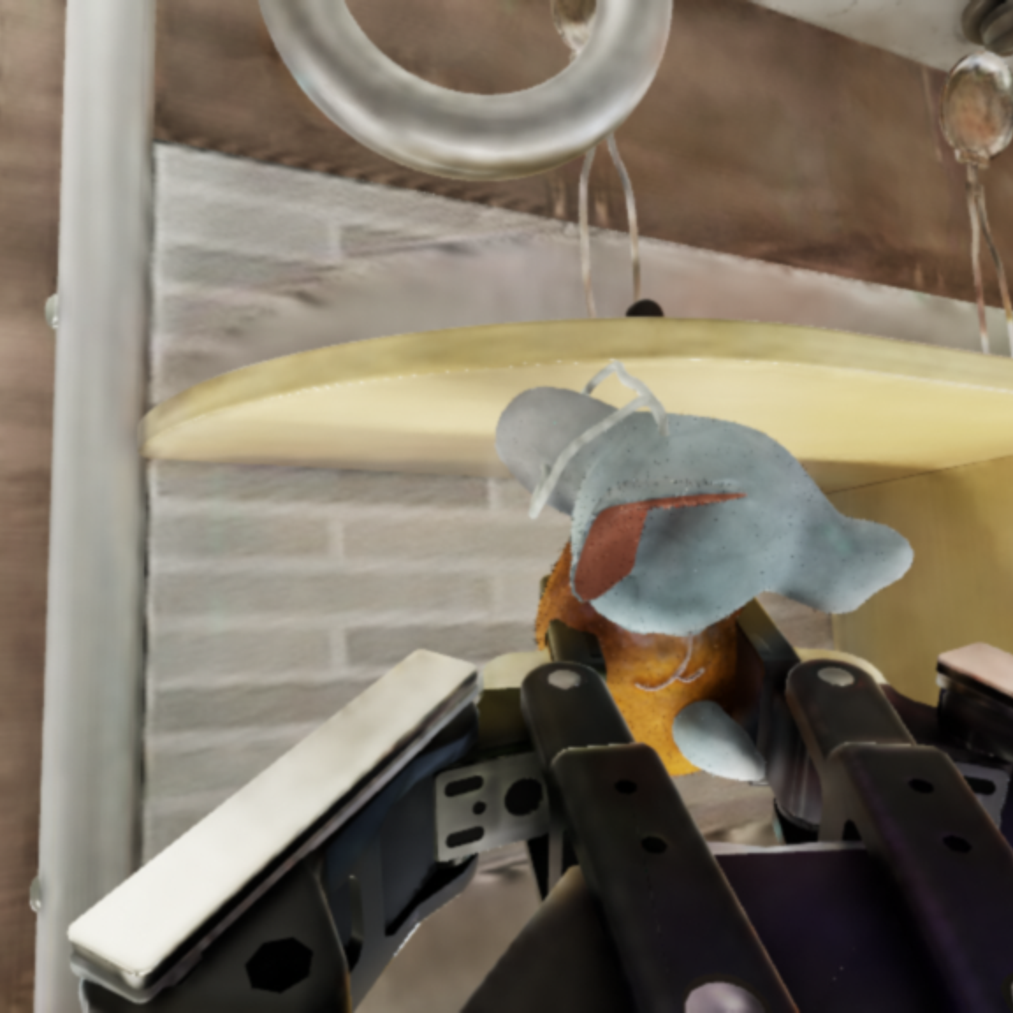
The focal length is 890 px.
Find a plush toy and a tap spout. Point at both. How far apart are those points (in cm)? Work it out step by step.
Plush toy: pixel (718, 498), depth ≈ 10.3 cm
Tap spout: pixel (352, 64), depth ≈ 18.9 cm
Difference in the image plane ≈ 10.8 cm
Depth difference = 18.9 − 10.3 = 8.6 cm
Distance = √(difference in the image plane² + depth difference²) = √(10.8² + 8.6²) = 13.8 cm
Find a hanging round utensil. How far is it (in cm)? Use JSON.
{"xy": [971, 111], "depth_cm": 39.2}
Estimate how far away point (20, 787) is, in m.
0.251
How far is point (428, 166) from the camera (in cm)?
19.8
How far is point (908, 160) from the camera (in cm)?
46.1
